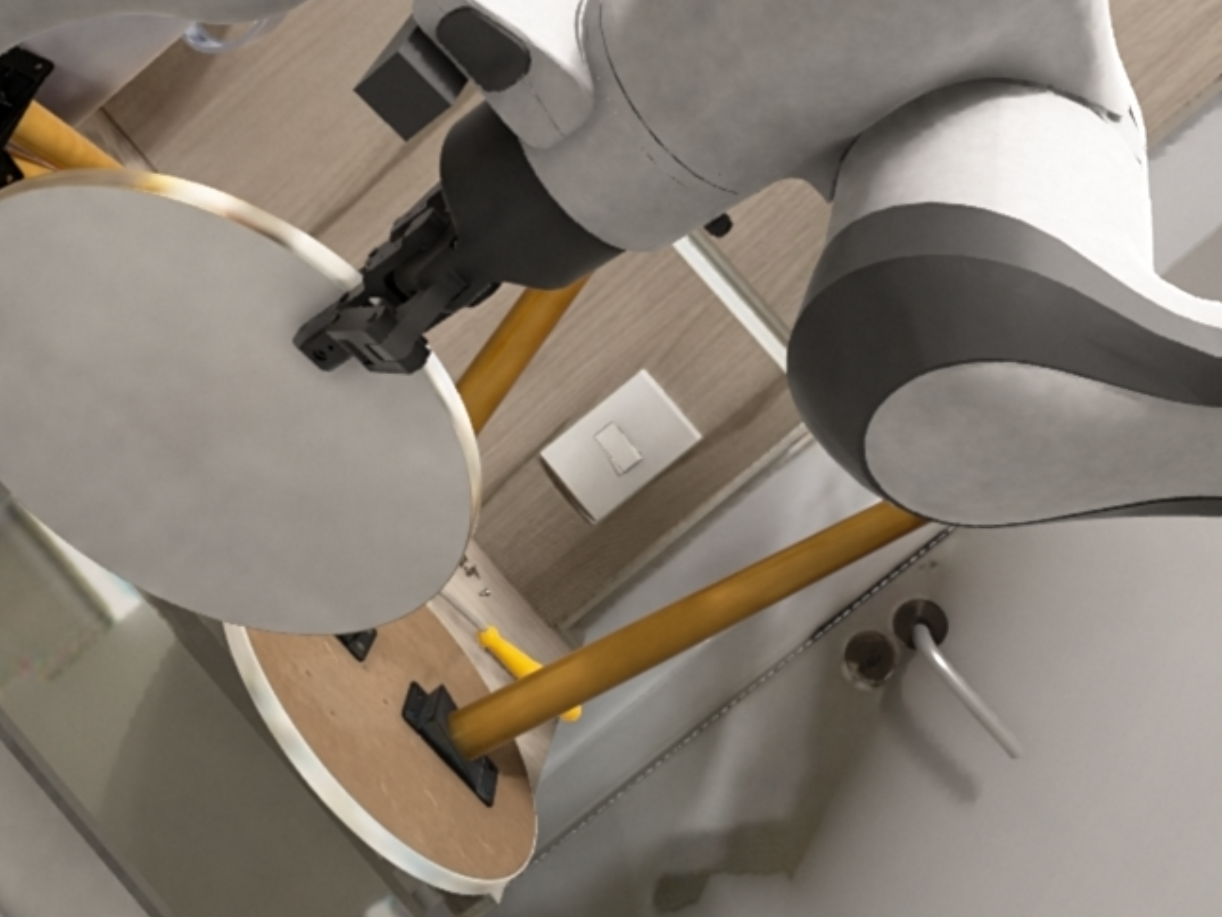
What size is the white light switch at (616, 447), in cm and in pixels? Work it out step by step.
Actual size: about 12.0 cm
Endpoints: (567, 487), (672, 402)
Size in the image = sqrt((672 - 567)^2 + (487 - 402)^2) = 135 px
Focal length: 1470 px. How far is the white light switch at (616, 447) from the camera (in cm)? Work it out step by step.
Depth = focal length * actual size / size in the image = 1470 * 12.0 / 135 = 130.7 cm
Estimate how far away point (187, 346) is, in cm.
65.4
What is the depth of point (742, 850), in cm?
137.7
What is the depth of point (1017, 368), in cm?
37.6
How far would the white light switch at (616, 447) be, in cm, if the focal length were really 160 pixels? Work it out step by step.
Depth = focal length * actual size / size in the image = 160 * 12.0 / 135 = 14.2 cm
